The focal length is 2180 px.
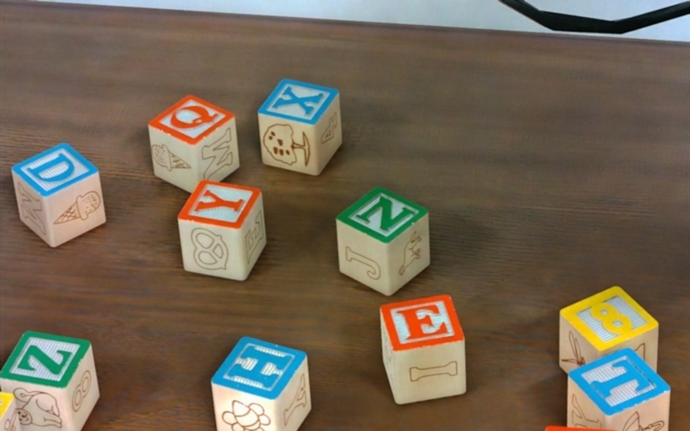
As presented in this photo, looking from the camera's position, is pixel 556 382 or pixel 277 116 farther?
pixel 277 116

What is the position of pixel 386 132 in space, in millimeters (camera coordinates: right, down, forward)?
(20, -40, 1050)

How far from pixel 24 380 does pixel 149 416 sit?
56 mm

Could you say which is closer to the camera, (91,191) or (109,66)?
(91,191)

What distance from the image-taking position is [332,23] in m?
1.128

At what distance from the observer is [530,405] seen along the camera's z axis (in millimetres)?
896

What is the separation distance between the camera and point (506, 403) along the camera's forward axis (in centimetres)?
89.7

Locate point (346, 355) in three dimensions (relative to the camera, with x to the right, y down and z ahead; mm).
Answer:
(1, 59, 926)

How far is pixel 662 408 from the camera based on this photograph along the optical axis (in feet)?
2.815

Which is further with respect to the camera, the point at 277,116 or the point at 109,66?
the point at 109,66

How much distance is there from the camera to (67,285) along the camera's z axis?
3.189ft

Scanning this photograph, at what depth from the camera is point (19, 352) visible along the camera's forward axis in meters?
0.892

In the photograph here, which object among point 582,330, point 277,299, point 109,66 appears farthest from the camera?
point 109,66

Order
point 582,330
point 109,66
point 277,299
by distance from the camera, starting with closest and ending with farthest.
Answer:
point 582,330, point 277,299, point 109,66

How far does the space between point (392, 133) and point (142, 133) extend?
0.121 metres

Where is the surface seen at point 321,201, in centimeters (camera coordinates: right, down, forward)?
(-1.1, -0.7, 101.1)

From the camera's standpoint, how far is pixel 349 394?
0.907 m

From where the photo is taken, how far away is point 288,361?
87.9 centimetres

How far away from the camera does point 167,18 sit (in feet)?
3.741

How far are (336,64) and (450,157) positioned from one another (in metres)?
0.098

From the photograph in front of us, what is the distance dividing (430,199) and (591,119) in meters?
0.098

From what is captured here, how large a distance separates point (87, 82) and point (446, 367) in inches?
11.71

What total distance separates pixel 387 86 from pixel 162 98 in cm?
11.2
